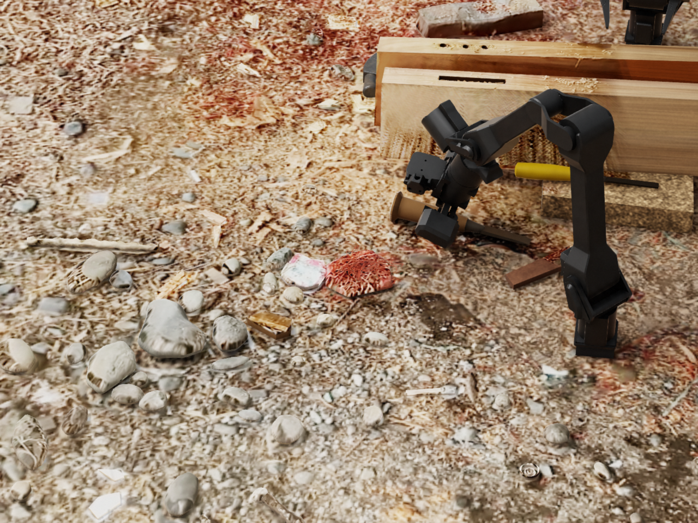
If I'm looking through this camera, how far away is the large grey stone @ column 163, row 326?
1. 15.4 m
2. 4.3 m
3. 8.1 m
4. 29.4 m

2. 4.3 m

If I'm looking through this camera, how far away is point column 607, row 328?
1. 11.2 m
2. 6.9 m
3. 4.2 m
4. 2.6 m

3. 4.2 m

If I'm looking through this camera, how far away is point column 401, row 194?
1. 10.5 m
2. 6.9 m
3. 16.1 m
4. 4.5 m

4. 4.5 m

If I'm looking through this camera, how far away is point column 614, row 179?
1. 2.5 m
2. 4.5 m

2. 4.5 m

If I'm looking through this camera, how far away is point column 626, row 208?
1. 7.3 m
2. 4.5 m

2. 4.5 m

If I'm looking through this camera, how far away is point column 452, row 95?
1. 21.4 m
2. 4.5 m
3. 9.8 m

2. 4.5 m

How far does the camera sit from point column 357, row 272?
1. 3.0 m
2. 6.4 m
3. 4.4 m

3. 4.4 m

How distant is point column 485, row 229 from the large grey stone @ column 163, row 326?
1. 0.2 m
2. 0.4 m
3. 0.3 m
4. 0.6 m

4. 0.6 m

